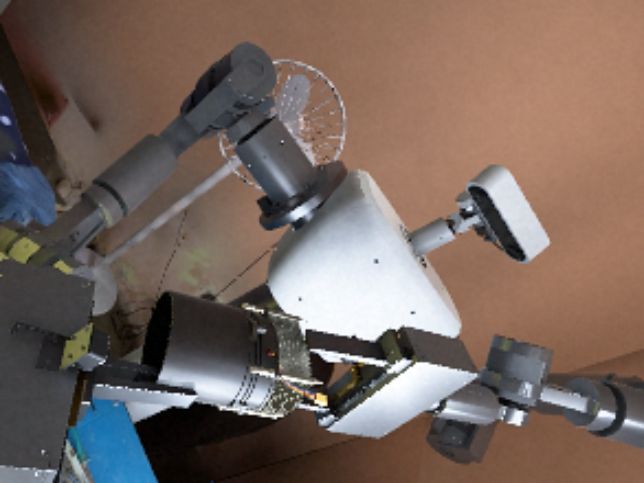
From the lens, the black cylinder at (176, 330) is about 1.1 ft away.
The depth of point (460, 394) is 1.8 ft.
Point (185, 282) lies at roughly 6.1 ft from the camera.
Measured from the camera, the closer of point (596, 255) and point (117, 113) is point (596, 255).
Point (354, 95) sits 5.4 ft from the camera.
